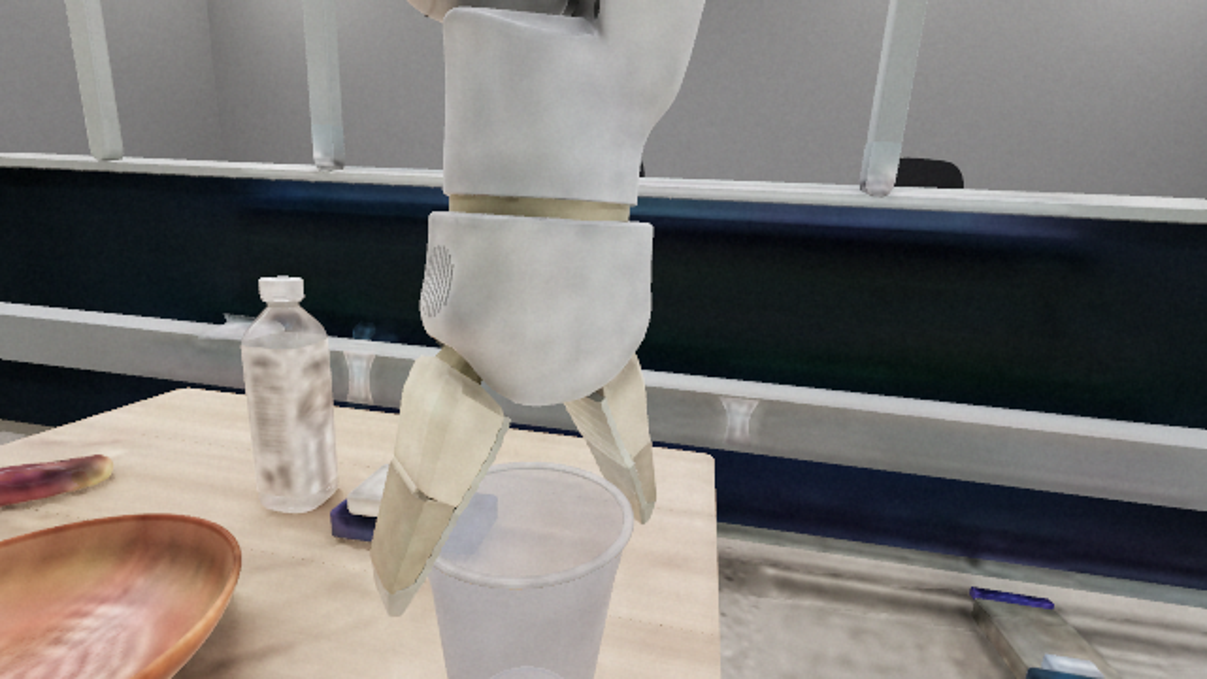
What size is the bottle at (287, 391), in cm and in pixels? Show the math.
Real size ≈ 20.0 cm
Edge pixels: (281, 299), (297, 512)
Size in the image = √((297 - 281)² + (512 - 299)²) = 214 px
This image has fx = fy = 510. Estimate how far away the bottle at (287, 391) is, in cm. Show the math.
Distance from the camera = focal length · real size / size in the image = 510 · 20.0 / 214 = 47.7 cm
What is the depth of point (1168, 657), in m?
0.960
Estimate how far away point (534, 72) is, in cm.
16.8
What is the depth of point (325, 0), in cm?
108.9
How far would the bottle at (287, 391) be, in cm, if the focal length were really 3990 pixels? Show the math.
Distance from the camera = focal length · real size / size in the image = 3990 · 20.0 / 214 = 372.9 cm
